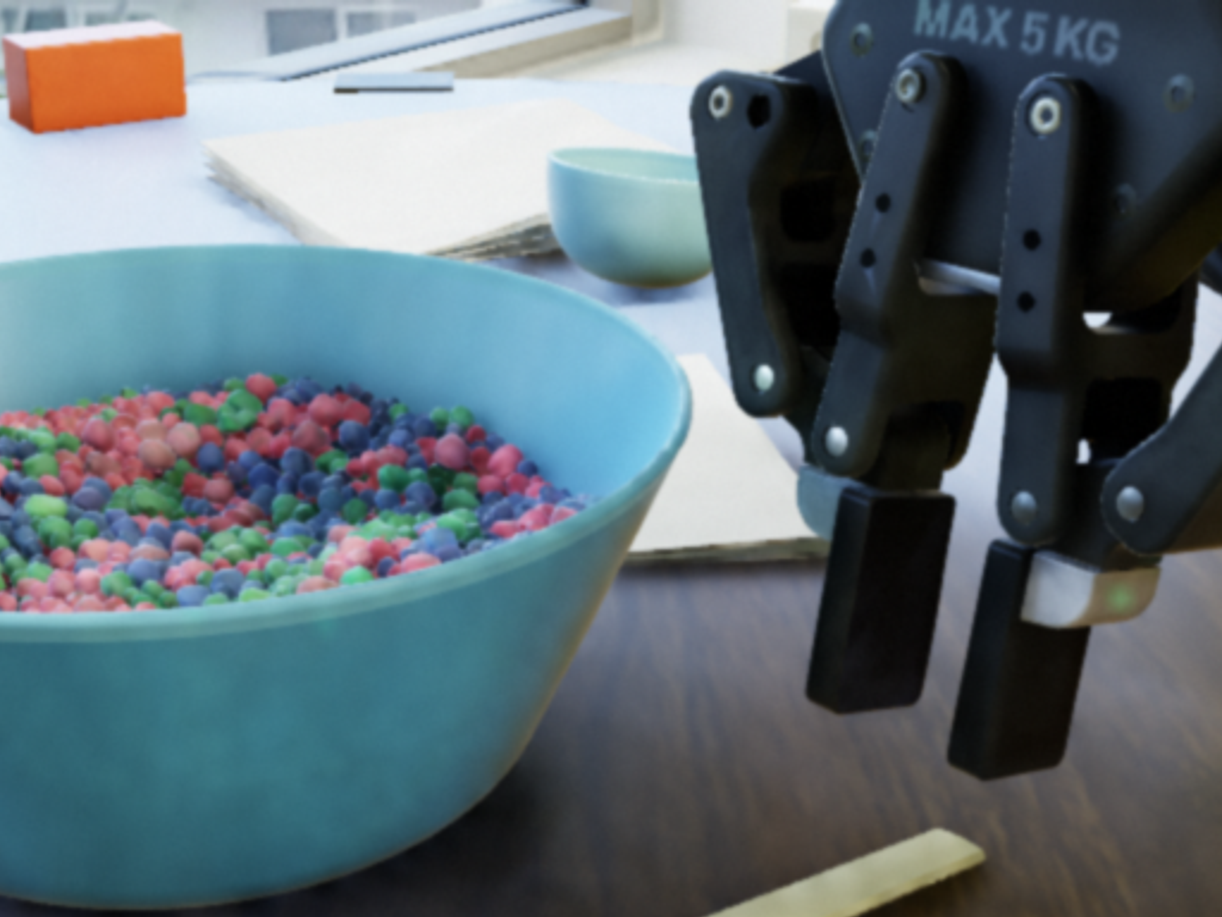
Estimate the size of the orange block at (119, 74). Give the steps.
Physical size: about 6.5 cm
Endpoints: (7, 85), (183, 68)
Size in pixels = sqrt((183 - 7)^2 + (85 - 68)^2) = 177 px
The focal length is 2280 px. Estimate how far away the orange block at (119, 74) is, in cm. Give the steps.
Depth = focal length * physical size / size in pixels = 2280 * 6.5 / 177 = 83.7 cm
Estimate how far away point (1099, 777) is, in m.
0.397
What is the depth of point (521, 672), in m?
0.349
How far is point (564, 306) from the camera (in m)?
0.430
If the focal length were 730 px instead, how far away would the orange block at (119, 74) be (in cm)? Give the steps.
Depth = focal length * physical size / size in pixels = 730 * 6.5 / 177 = 26.8 cm
